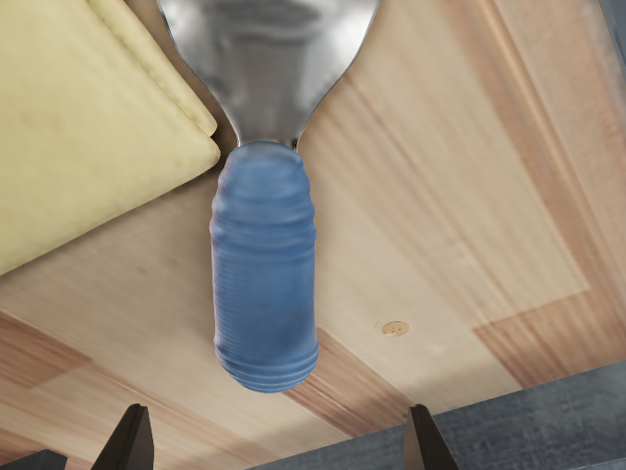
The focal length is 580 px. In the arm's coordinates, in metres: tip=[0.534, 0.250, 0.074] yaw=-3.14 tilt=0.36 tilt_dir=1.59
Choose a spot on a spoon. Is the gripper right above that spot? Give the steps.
Spoon: pixel (271, 57)
Going straight down, the gripper lands at: (279, 321)
Gap right in the image ≈ 0.000 m
Gap up in the image ≈ 0.050 m
Image right, in the arm's axes = (cos(yaw), sin(yaw)) = (cos(-3.14), sin(-3.14)) = (-1.000, -0.002)
Image up, in the arm's axes = (-sin(yaw), cos(yaw)) = (0.002, -1.000)
Move = gap right · image right + gap up · image up = 0.000 · (-1.000, -0.002) + 0.050 · (0.002, -1.000) = (0.000, -0.050) m
New position = tip + move = (0.534, 0.250) + (0.000, -0.050) = (0.534, 0.200) m
Distance to move = √(0.000² + (-0.050)²) = 0.050 m
Lined up (within 0.02 m)? 0.050 ≥ 0.02, so no
